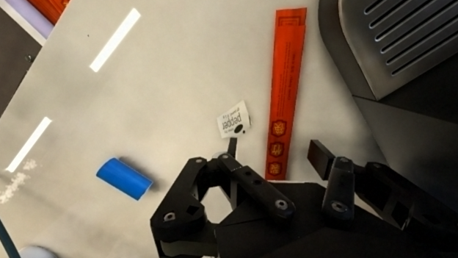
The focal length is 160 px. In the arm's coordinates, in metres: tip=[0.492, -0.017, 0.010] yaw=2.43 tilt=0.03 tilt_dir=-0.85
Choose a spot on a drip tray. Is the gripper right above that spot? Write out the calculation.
Drip tray: at (354, 79)
Going straight down, the gripper lands at: (268, 136)
Error right in the picture ≈ 0.072 m
Error up in the picture ≈ 0.065 m
Picture right, in the arm's axes = (cos(yaw), sin(yaw)) = (cos(2.43), sin(2.43)) = (-0.757, 0.653)
Picture up, in the arm's axes = (-sin(yaw), cos(yaw)) = (-0.653, -0.757)
Move = error right × picture right + error up × picture up = 0.072 × (-0.757, 0.653) + 0.065 × (-0.653, -0.757) = (-0.097, -0.002) m
Goal = tip + move = (0.492, -0.017) + (-0.097, -0.002) = (0.395, -0.019) m
Distance to move = √((-0.097)² + (-0.002)²) = 0.097 m
Lined up (within 0.02 m)? 0.097 ≥ 0.02, so no
